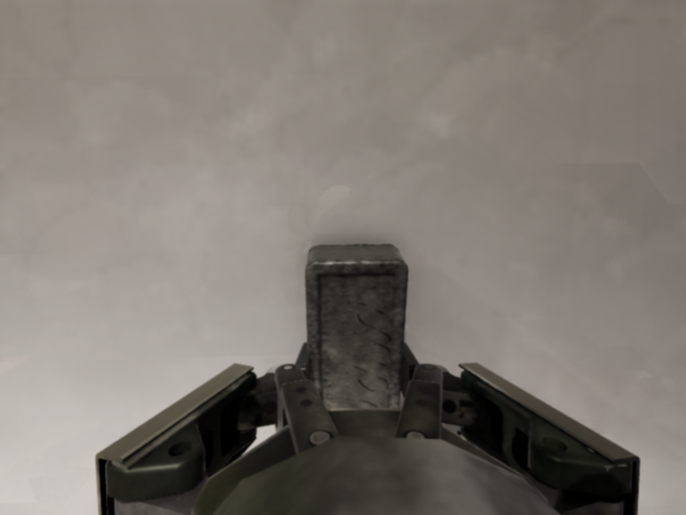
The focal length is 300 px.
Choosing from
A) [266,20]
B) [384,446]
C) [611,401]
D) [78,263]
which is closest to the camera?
[384,446]

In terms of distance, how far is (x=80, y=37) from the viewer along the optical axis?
0.157 metres

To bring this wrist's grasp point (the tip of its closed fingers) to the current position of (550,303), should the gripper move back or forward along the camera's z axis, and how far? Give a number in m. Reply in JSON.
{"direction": "forward", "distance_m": 0.019}

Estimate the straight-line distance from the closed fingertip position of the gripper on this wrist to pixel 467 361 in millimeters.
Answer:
87

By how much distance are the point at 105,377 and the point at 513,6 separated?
33.9 cm

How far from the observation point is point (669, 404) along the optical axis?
0.221 meters

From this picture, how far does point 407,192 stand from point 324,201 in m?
0.051

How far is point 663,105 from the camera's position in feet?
0.559

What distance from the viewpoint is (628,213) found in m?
0.185

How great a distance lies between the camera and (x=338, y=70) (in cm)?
16.3

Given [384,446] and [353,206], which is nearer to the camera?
[384,446]

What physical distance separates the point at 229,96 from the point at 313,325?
13.5 centimetres

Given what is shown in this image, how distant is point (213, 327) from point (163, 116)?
0.131 meters

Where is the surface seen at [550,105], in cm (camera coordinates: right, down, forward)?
(11.9, -8.7, 16.9)

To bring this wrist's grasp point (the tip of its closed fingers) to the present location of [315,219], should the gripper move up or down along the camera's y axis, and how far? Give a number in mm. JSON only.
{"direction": "up", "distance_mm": 84}

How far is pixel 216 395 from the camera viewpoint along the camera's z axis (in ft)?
0.352

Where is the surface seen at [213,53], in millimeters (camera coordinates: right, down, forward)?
(-70, -110, 160)

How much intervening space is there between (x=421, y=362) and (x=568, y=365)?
106 mm

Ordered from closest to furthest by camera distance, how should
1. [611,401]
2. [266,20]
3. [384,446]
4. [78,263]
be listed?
[384,446]
[266,20]
[78,263]
[611,401]

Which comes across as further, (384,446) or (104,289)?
(104,289)

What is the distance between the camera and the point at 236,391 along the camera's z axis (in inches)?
4.54

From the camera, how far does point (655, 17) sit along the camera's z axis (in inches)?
6.29

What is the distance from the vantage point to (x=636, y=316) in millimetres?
202

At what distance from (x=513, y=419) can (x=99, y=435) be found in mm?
275

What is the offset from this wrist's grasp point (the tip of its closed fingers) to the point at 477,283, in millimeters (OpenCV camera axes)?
(82, -44, 15)

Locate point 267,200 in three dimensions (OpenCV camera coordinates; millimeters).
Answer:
(-46, -34, 179)

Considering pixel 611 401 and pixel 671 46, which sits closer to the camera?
pixel 671 46
